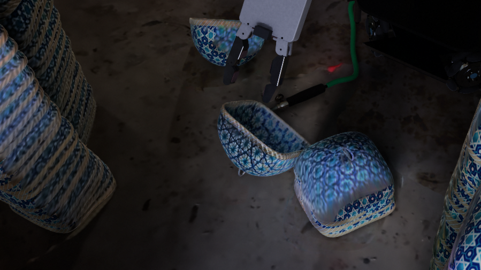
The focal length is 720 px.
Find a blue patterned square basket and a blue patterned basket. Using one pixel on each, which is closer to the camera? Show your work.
Blue patterned square basket: at (252, 123), depth ≈ 194.2 cm
Blue patterned basket: at (348, 187), depth ≈ 168.1 cm
Comparison: 168.1 < 194.2
Closer: blue patterned basket
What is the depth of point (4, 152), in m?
1.452
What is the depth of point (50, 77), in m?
1.701
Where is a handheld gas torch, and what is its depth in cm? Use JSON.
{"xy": [300, 98], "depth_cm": 200.7}
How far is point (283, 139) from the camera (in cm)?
192.5
